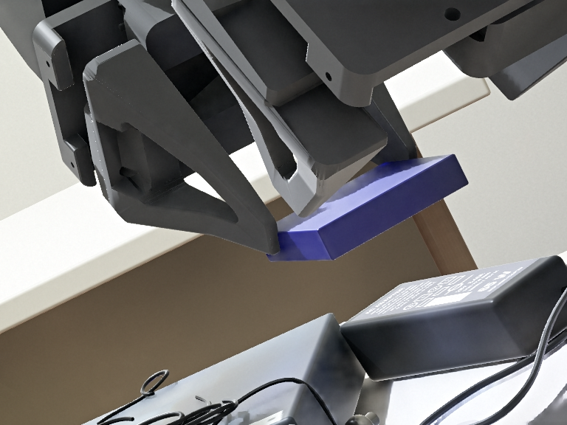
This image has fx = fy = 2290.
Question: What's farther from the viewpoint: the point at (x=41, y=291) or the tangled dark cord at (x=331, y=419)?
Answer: point at (x=41, y=291)

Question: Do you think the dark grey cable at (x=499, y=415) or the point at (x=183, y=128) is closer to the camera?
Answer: point at (x=183, y=128)

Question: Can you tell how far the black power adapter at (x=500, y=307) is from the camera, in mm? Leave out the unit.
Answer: 926

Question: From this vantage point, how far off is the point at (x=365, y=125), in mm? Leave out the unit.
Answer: 557

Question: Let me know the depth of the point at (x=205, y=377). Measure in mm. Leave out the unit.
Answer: 1014

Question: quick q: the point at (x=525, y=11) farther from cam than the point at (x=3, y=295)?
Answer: Nope

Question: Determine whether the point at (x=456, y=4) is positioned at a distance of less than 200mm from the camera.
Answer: Nope

